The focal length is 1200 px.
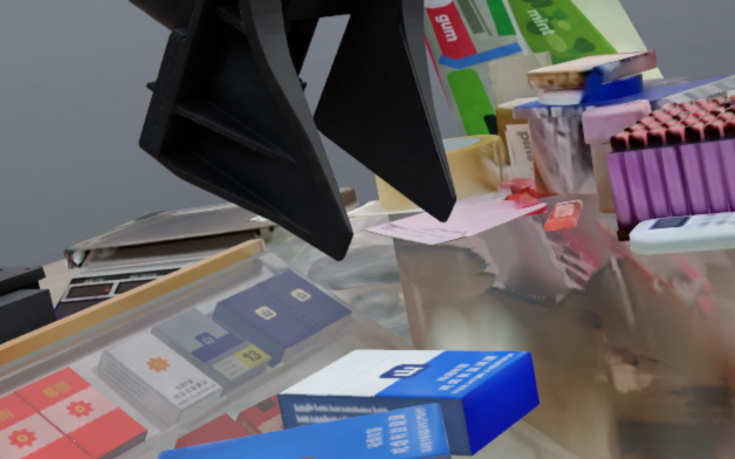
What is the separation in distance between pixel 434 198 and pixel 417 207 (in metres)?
0.512

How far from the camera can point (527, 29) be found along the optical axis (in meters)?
1.054

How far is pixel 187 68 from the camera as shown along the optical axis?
0.420 metres

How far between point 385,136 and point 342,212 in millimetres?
77

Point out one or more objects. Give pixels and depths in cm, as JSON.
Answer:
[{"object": "pink paper sheet", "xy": [461, 221], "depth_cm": 88.4}]

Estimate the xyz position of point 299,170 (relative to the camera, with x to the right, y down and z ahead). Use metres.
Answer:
(-0.024, -0.021, 0.422)

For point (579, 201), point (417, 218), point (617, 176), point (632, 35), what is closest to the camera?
point (617, 176)

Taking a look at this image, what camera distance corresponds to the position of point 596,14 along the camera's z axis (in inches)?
40.81

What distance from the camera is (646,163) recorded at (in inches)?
27.81

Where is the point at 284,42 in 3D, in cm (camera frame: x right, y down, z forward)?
(-2.9, -6.5, 41.6)

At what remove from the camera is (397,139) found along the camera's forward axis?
0.484 m

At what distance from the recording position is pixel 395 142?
485 millimetres

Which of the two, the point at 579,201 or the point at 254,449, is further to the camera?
the point at 579,201

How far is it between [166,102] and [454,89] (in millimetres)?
721

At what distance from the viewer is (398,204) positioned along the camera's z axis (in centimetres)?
100.0

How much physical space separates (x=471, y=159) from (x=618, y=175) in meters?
0.275

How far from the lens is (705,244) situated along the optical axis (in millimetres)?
663

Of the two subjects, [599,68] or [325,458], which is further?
[599,68]
